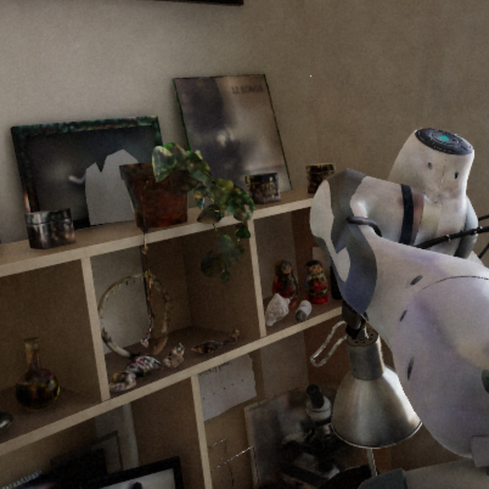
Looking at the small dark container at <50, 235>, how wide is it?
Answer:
around 3.0 inches
